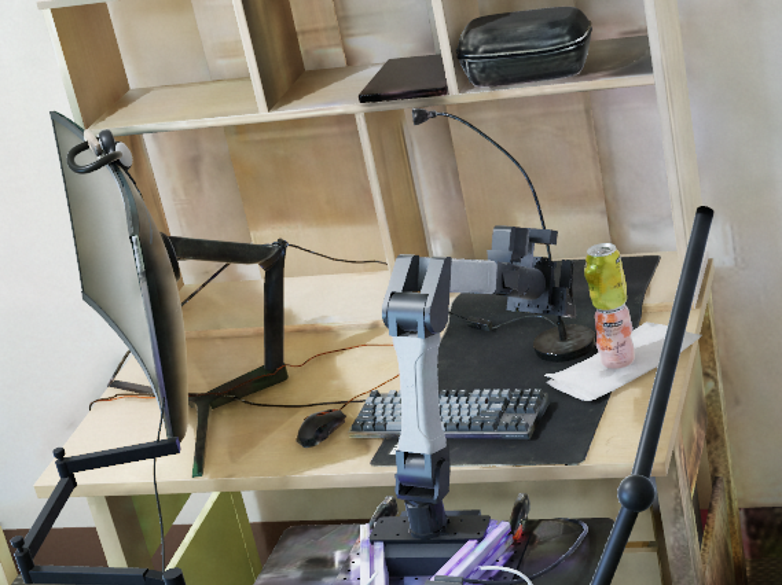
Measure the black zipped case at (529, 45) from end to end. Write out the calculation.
Physical size: about 25.4 cm
Edge pixels: (457, 54), (590, 39)
Apparent size = sqrt((590 - 457)^2 + (54 - 39)^2) = 134 px
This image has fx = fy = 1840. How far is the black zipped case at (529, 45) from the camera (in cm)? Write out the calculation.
Distance from the camera = focal length * physical size / apparent size = 1840 * 25.4 / 134 = 348.8 cm
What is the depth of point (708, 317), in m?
3.80
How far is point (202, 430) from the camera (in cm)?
357.5
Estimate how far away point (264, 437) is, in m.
3.53
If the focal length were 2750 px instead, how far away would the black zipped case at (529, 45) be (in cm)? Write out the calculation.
Distance from the camera = focal length * physical size / apparent size = 2750 * 25.4 / 134 = 521.3 cm
